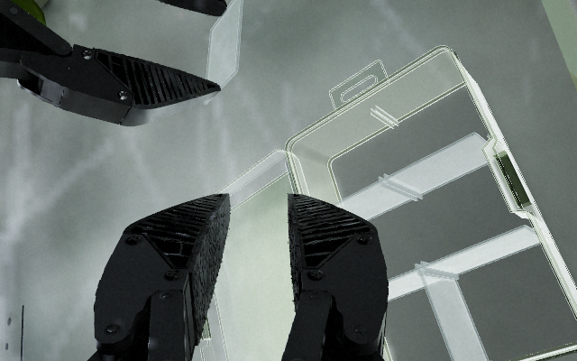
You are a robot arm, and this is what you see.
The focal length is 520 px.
alignment offset from the tool axis to the clear short divider seen at (221, 41):
3 cm left, 5 cm up
TCP centering move for point (117, 19):
18 cm left, 2 cm up
the clear long divider seen at (432, 175) left or right of hand:
Right
lateral correction for point (178, 60):
Left
lateral correction for point (220, 183):
Left
approach-axis distance from the jaw tips to the clear long divider seen at (432, 175):
8 cm
